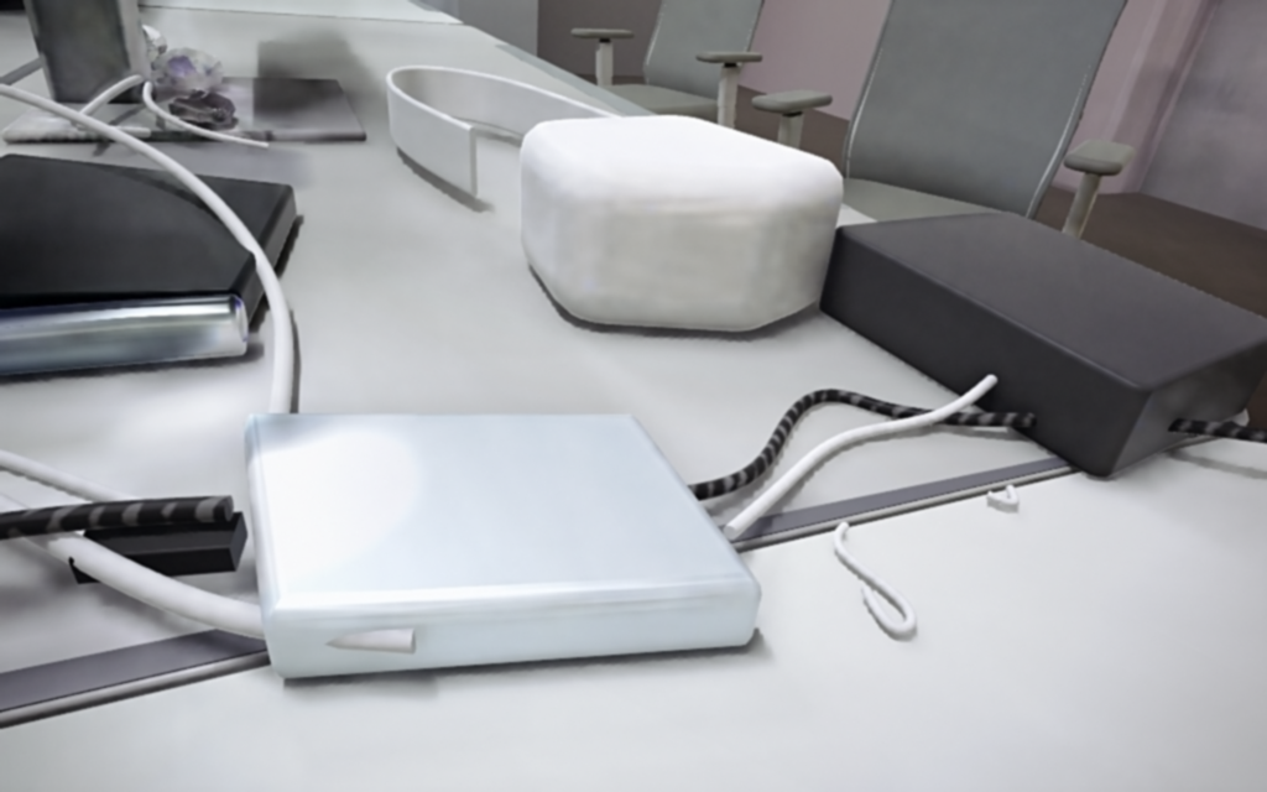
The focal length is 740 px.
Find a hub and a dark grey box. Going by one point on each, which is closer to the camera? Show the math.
Hub: at (600, 572), depth ~ 16.1 cm
Dark grey box: at (975, 316), depth ~ 27.8 cm
Depths: 16.1 < 27.8
Answer: hub
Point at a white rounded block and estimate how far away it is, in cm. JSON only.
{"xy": [682, 210], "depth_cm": 28.8}
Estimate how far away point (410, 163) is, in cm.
53.3
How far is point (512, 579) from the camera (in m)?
0.157
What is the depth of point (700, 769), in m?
0.147
